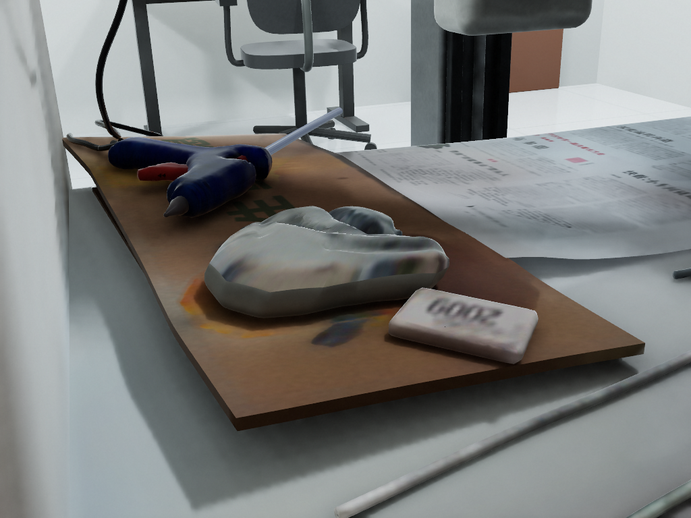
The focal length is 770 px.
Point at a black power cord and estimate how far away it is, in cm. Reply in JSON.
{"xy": [106, 48], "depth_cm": 47.5}
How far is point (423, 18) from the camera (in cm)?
100.7
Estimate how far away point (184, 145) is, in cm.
52.9
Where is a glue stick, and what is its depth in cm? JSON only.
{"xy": [294, 135], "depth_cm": 61.3}
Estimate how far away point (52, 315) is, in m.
0.312
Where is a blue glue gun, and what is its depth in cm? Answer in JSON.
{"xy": [221, 173], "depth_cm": 47.1}
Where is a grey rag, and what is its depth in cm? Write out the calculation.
Position in the image: (300, 248)
Endpoints: (204, 276), (434, 240)
Apparent size = √((434 - 204)² + (276 - 240)²) = 233 px
Physical size ≈ 11.5 cm
Distance from the camera = focal length · physical size / apparent size = 770 · 11.5 / 233 = 38.0 cm
